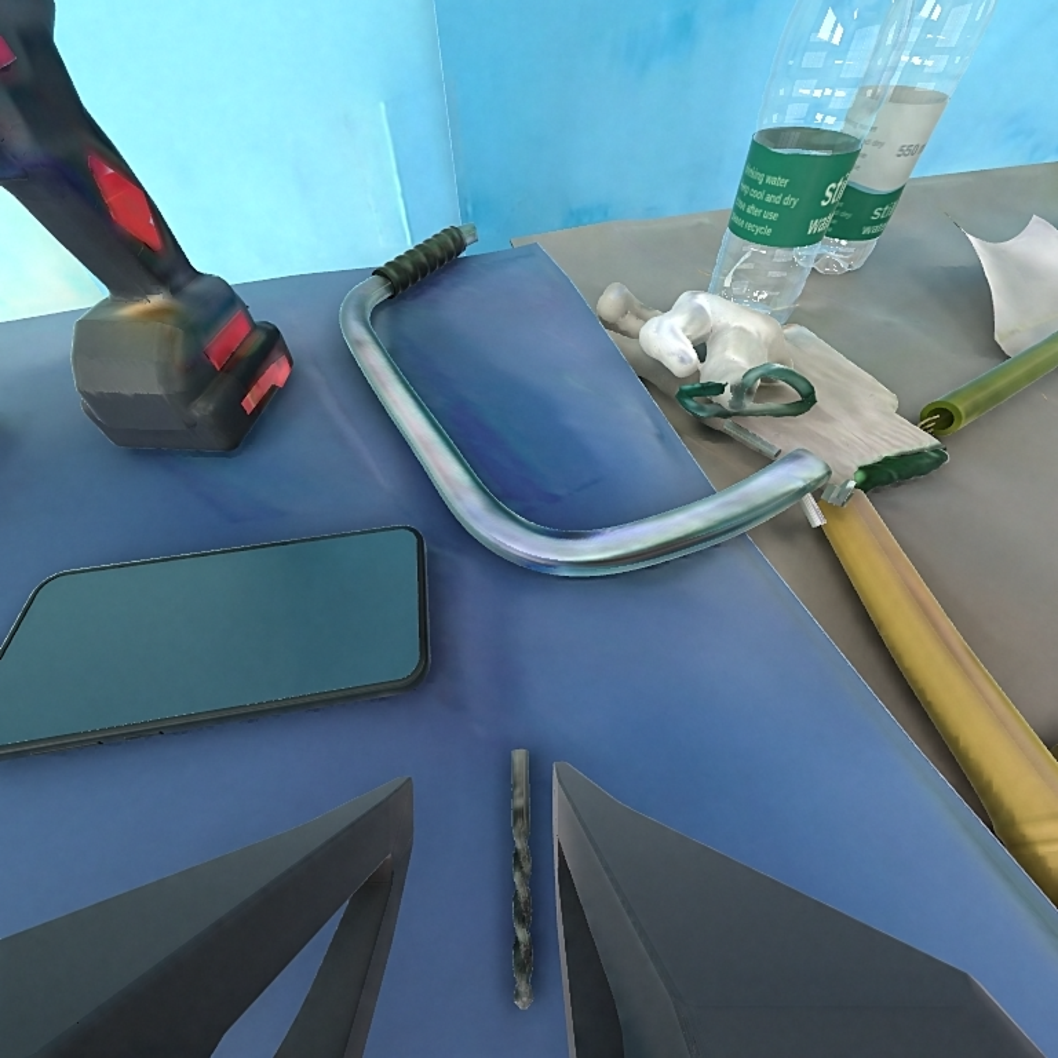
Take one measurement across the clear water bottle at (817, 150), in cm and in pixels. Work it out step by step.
Real size ≈ 6.0 cm
Edge pixels: (756, 126), (854, 165)
Size in the image = √((854 − 756)² + (165 − 126)²) = 105 px
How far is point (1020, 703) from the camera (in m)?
0.185
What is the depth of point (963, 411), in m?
0.266
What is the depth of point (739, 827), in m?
0.148
